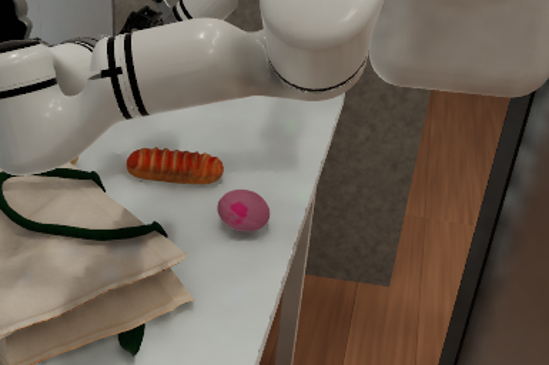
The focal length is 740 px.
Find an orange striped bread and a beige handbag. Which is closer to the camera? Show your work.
Orange striped bread: at (173, 163), depth ≈ 110.0 cm
Beige handbag: at (67, 245), depth ≈ 86.3 cm
Comparison: 86.3 < 110.0
Closer: beige handbag
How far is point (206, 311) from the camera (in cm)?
85.2
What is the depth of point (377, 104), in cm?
188.2
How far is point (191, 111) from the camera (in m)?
1.34
